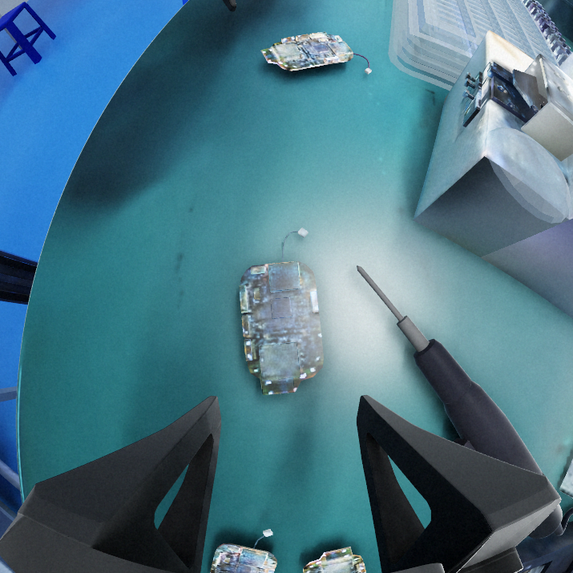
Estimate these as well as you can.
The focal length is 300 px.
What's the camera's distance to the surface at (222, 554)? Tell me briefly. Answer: Close to 127 mm.
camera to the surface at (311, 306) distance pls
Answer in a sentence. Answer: It's about 148 mm away.
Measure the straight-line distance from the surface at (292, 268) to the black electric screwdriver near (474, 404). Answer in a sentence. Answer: They're about 124 mm apart.
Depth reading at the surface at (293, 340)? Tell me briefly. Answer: 146 mm or so.
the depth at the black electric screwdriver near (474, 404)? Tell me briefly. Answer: Somewhere near 128 mm.
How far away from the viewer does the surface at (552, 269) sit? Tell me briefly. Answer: About 126 mm from the camera.
